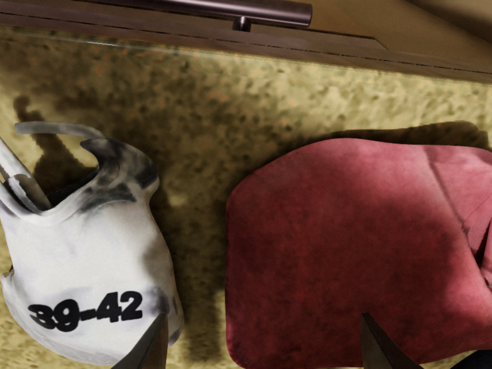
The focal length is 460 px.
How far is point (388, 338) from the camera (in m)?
0.158
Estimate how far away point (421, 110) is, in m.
0.198
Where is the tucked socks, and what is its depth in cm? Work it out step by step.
Pixel: (78, 259)
Edges: (9, 251), (152, 214)
Span in pixels = sqrt((152 - 9)^2 + (251 - 214)^2) = 148 px
Real span ≈ 5.7 cm
Depth = focal length * real span / span in pixels = 460 * 5.7 / 148 = 17.7 cm
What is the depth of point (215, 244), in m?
0.228
